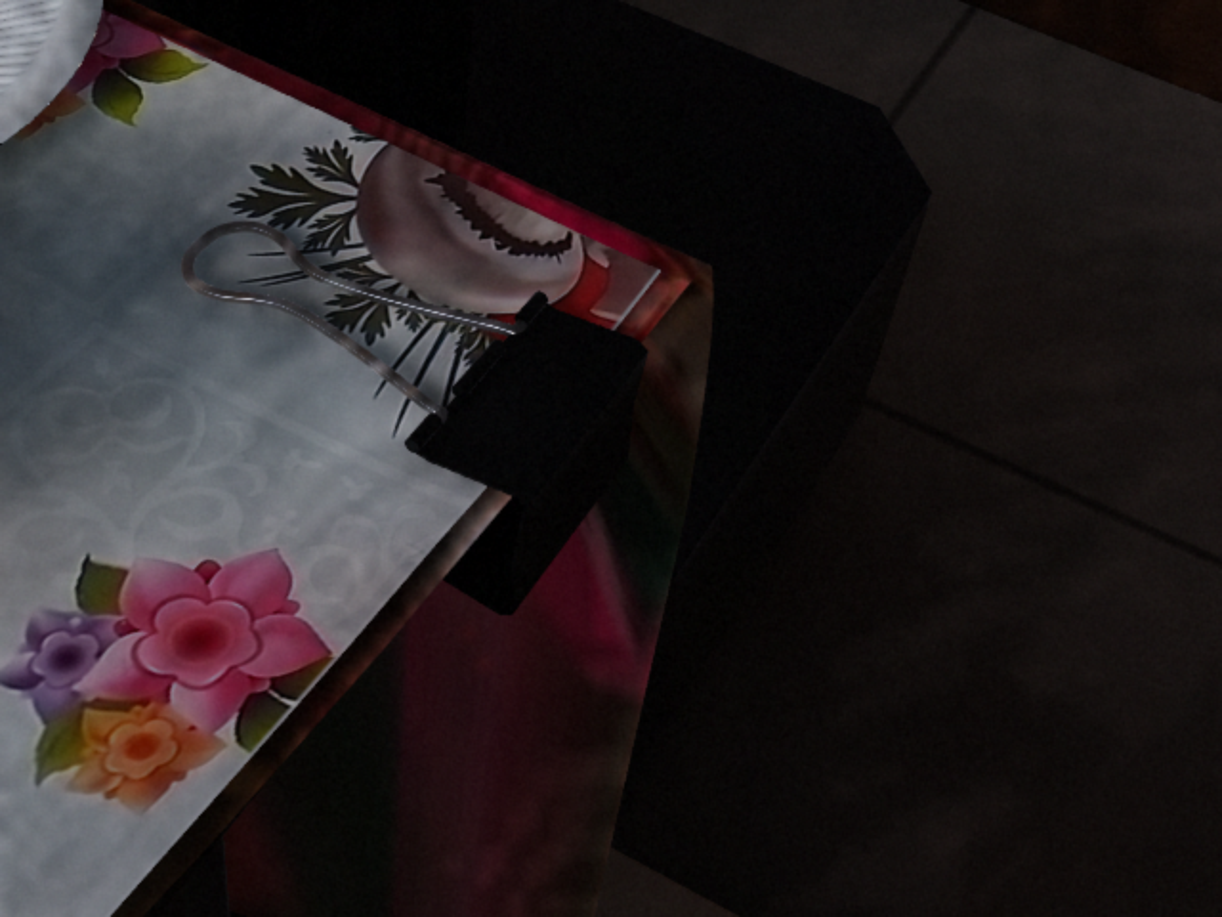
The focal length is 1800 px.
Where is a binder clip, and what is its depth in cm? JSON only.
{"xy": [556, 388], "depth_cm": 36.2}
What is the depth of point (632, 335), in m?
0.384
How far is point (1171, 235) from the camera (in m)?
1.554
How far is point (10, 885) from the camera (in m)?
0.277
